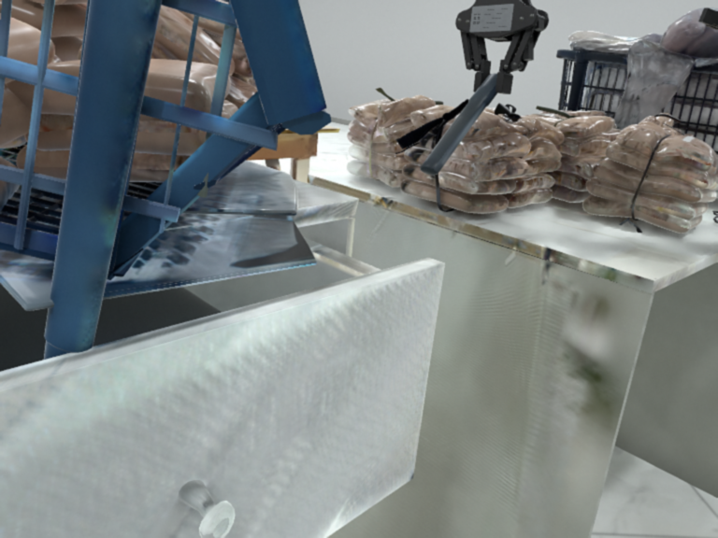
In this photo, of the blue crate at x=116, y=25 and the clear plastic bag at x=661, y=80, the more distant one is the clear plastic bag.
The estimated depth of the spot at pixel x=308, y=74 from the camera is 29.2 cm.
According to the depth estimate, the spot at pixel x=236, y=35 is 66.9 cm from the camera.
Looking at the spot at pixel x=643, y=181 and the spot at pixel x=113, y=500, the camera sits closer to the spot at pixel x=113, y=500.
